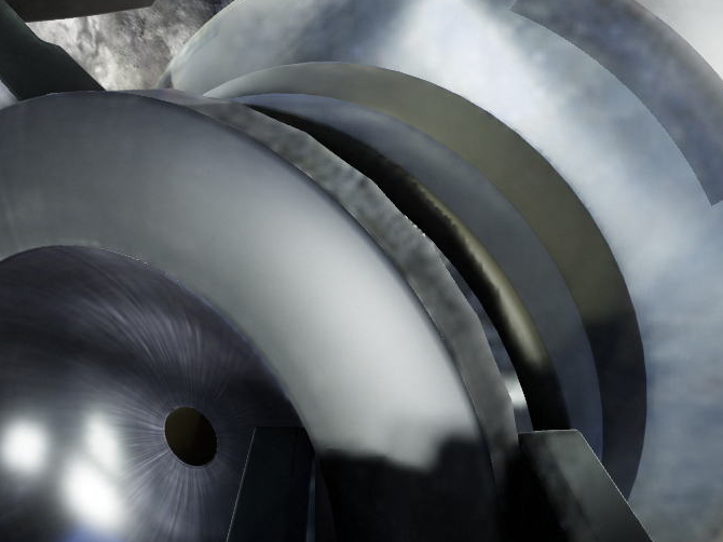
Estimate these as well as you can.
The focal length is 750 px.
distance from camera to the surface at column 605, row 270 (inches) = 4.4
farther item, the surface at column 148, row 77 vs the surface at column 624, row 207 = surface at column 148, row 77
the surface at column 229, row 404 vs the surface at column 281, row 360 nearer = surface at column 281, row 360
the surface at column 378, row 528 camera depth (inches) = 2.8
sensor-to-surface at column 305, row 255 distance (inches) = 2.7
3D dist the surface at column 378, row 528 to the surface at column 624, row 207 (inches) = 2.9
